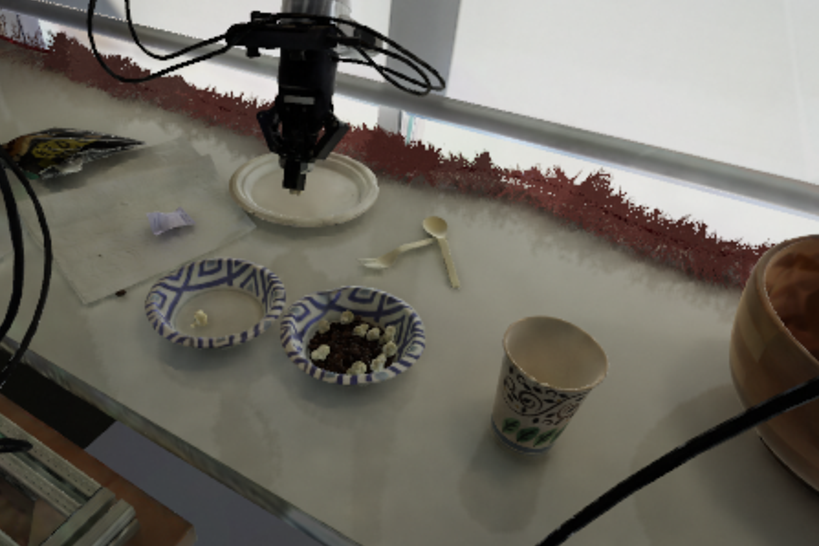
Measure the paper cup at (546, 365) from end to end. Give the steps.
Real span: about 12.6 cm
Edges: (492, 436), (576, 326)
Span in the image = sqrt((576 - 492)^2 + (436 - 326)^2) = 138 px
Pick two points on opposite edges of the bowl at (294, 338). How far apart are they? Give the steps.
Real span: about 14.8 cm
Edges: (280, 336), (424, 336)
Span in the image = 424 - 280 = 144 px
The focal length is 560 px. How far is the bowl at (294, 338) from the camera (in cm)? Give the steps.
Depth = focal length * real span / span in the image = 560 * 14.8 / 144 = 57.6 cm
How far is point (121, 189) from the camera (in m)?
0.812
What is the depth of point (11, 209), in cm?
29.4
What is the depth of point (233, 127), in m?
1.016
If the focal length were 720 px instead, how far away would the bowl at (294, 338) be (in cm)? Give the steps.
Depth = focal length * real span / span in the image = 720 * 14.8 / 144 = 74.0 cm
